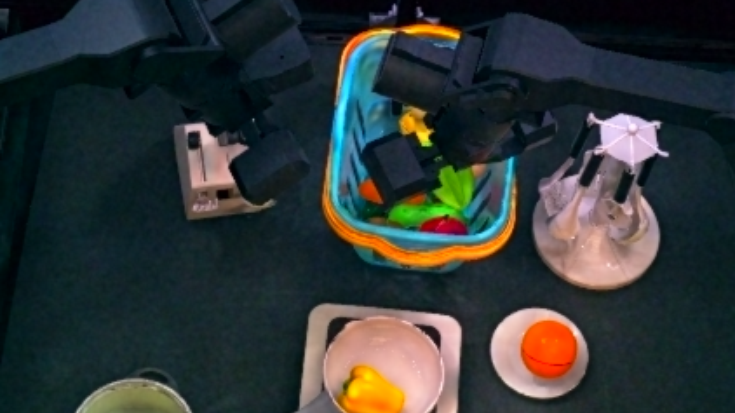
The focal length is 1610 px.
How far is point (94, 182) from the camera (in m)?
1.702
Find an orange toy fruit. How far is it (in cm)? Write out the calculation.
Location: (558, 342)
Endpoints: (522, 342), (576, 342)
Size in pixels = 576 - 522 = 54 px
True size ≈ 5.4 cm
Distance from the camera = focal length * true size / size in pixels = 1610 * 5.4 / 54 = 161.0 cm
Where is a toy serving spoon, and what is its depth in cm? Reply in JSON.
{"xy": [568, 222], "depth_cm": 166.3}
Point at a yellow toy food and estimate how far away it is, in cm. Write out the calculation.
Location: (363, 385)
Endpoints: (344, 383), (399, 411)
Size in pixels = sqrt((399 - 344)^2 + (411 - 383)^2) = 62 px
True size ≈ 5.9 cm
Distance from the camera = focal length * true size / size in pixels = 1610 * 5.9 / 62 = 153.2 cm
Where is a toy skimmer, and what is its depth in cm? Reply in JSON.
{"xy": [549, 199], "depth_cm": 169.8}
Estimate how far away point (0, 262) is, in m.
1.642
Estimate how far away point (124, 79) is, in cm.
125.2
